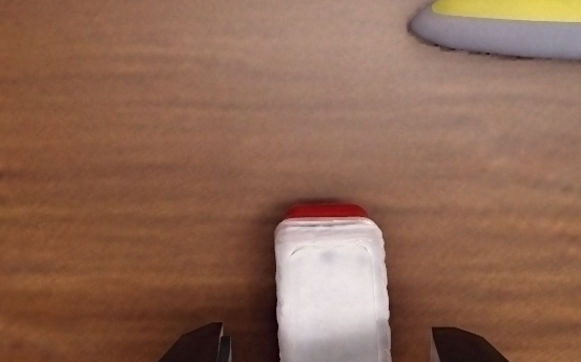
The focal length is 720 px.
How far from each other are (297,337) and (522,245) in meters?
0.07

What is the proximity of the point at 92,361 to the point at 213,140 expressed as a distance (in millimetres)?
76

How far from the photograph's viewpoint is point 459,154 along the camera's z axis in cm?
20.3

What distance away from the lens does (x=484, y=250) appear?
208 mm

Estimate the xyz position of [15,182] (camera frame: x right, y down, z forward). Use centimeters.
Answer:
(-7.8, 0.0, 20.8)

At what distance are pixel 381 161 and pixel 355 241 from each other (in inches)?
1.40

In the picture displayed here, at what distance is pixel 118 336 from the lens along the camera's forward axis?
0.22 m

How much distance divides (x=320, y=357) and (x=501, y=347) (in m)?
0.06

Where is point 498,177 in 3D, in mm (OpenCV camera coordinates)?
(59, -1, 204)

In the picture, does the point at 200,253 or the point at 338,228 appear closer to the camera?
the point at 338,228

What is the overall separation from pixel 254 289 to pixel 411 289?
46mm

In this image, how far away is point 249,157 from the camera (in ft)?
0.67

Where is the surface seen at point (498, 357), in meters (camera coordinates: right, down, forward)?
(0.044, 0.038, 0.154)

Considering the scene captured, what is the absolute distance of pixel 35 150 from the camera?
0.21m

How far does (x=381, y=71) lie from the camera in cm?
20.0

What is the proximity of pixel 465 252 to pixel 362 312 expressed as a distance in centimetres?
4.6

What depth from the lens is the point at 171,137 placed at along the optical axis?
0.20 meters

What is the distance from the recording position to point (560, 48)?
0.604ft

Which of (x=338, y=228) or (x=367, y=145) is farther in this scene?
(x=367, y=145)

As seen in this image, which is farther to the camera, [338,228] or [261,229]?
[261,229]

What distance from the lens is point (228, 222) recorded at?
8.22 inches
